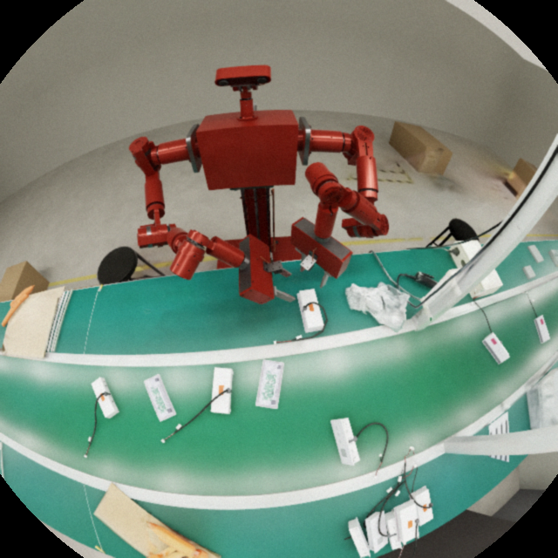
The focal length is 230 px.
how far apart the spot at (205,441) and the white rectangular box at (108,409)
33 cm

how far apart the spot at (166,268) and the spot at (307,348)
153 cm

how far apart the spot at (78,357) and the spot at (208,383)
54 cm

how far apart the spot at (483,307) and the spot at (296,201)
186 cm

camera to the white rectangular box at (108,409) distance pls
52 cm

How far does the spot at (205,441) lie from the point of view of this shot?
52 cm

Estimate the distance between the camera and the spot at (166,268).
178 cm

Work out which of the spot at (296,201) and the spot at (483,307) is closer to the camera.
The spot at (483,307)

